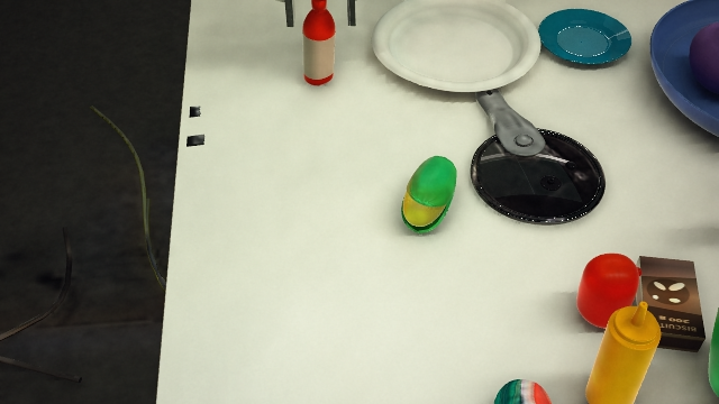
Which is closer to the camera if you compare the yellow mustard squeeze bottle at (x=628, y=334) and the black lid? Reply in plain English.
The yellow mustard squeeze bottle sits closer.
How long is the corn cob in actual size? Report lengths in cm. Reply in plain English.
Roughly 7.3 cm at its longest.
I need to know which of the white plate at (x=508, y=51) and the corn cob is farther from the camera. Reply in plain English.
The white plate is further.
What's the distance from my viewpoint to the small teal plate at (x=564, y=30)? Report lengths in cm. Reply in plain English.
I'd estimate 94.8 cm.
